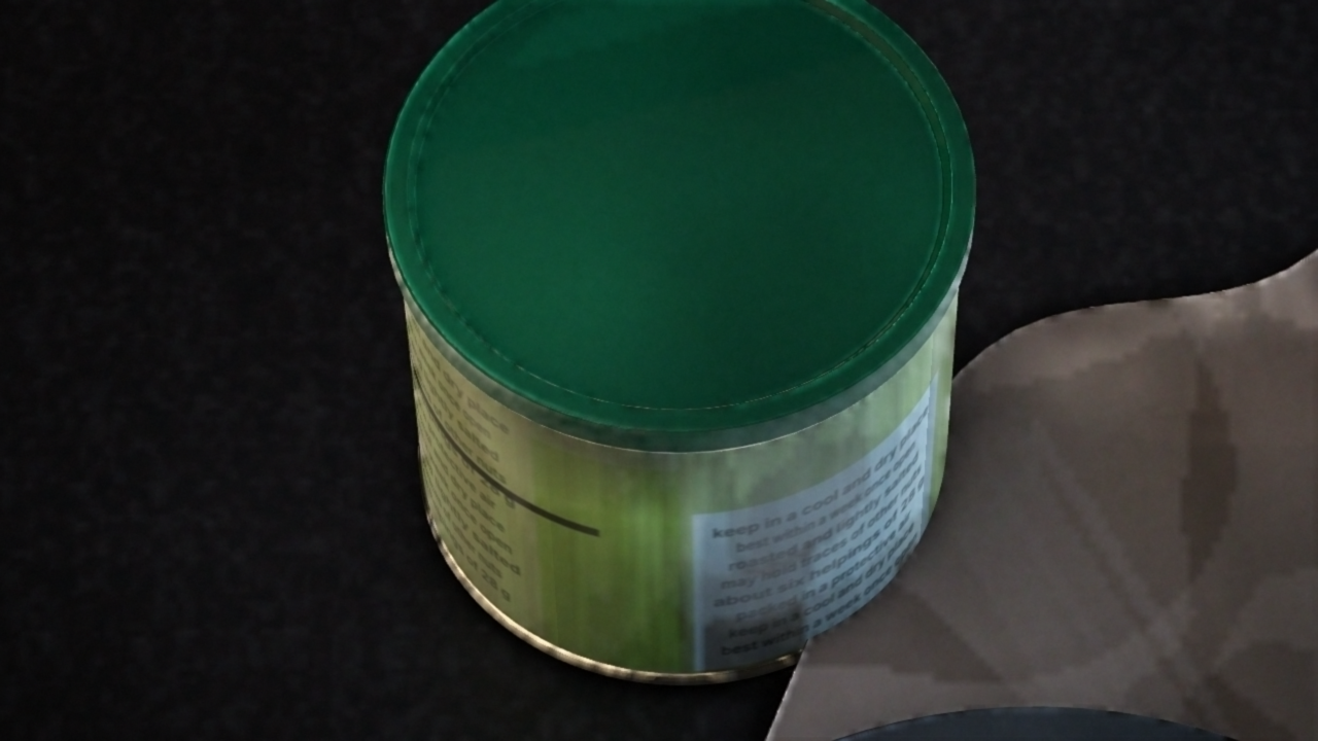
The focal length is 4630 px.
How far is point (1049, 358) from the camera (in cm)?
73.3
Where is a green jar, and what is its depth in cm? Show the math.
Pixel: (755, 336)
Endpoints: (409, 342), (954, 342)
Size in pixels = 954 - 409 = 545 px
Physical size ~ 8.0 cm
Depth = focal length * physical size / size in pixels = 4630 * 8.0 / 545 = 68.0 cm
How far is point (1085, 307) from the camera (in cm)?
75.0
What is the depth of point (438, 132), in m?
0.68
